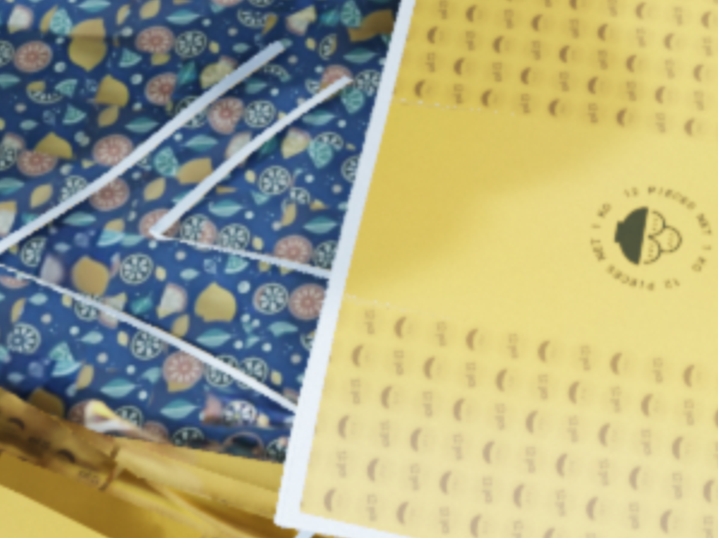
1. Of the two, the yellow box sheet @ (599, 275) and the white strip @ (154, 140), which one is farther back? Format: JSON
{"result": "white strip"}
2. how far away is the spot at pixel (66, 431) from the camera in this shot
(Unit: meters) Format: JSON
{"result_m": 1.82}
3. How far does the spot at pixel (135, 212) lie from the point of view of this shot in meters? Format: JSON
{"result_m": 2.00}
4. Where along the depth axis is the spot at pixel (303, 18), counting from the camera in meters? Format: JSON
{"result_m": 2.13}
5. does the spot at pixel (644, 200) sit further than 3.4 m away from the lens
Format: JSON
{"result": false}
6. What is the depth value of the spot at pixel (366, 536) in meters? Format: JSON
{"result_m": 1.61}
